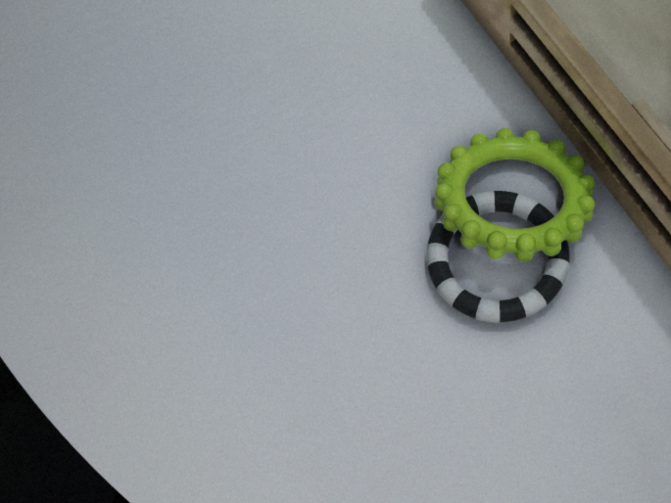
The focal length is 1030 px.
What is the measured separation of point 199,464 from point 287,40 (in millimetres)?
210

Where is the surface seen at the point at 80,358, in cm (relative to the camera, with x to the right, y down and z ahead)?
(-11.2, 4.7, 45.1)

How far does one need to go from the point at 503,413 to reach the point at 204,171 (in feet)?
0.581

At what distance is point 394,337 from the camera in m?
0.437

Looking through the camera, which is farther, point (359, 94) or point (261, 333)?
point (359, 94)

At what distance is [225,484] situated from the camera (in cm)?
42.0

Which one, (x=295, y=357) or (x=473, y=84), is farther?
(x=473, y=84)

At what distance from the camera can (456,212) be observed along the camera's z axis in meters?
0.429

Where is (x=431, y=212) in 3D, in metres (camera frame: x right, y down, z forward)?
(0.043, -0.017, 0.458)

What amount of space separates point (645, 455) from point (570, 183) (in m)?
0.116

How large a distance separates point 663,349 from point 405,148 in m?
0.144

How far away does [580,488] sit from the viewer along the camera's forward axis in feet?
1.321

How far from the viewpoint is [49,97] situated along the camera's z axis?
509mm

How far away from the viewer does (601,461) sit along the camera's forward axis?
0.406 metres

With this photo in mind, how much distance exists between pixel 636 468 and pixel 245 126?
0.231 metres

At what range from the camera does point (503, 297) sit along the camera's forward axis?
1.437ft

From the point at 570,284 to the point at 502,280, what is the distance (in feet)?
0.094

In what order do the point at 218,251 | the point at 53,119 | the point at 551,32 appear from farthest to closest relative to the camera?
the point at 53,119 > the point at 218,251 > the point at 551,32

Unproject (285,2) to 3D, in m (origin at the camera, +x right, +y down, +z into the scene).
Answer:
(-0.025, -0.125, 0.515)

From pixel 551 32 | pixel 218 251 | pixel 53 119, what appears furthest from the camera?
pixel 53 119

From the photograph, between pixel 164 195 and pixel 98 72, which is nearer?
pixel 164 195

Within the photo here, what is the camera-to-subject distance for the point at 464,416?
1.376 ft

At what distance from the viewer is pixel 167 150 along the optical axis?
0.488m
